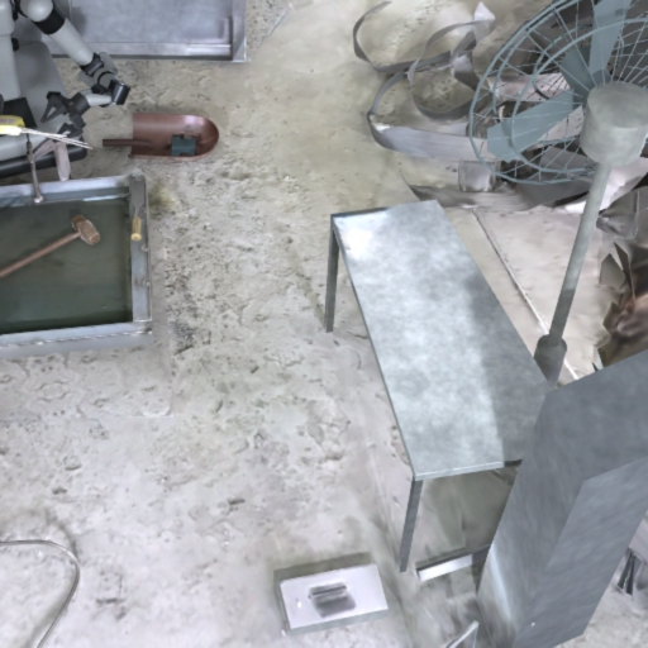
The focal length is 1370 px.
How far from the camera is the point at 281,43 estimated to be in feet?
16.358

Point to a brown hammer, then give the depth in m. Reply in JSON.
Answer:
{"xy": [93, 238], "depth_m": 4.163}

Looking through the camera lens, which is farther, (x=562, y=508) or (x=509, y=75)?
(x=509, y=75)

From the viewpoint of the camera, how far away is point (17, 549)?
367.2 centimetres

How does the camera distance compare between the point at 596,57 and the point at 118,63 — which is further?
the point at 118,63

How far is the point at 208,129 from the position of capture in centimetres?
464.5

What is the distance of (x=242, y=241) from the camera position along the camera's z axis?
14.394ft

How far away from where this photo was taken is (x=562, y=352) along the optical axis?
11.903 ft

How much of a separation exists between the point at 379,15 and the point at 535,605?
2609 mm

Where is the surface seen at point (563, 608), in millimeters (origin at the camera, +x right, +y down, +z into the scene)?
(592, 701, 3368)

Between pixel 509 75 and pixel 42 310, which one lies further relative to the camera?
pixel 509 75

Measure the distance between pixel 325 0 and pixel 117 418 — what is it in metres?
2.009

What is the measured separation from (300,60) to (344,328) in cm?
123.3

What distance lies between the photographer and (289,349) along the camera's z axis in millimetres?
4126

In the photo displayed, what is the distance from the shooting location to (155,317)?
4181 millimetres

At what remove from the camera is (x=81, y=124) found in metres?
3.972

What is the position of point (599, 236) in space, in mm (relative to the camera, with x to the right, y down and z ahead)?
(901, -288, 4467)

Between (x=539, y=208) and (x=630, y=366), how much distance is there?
159.4 cm

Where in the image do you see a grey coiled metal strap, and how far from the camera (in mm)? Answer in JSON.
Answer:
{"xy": [419, 139], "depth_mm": 4586}
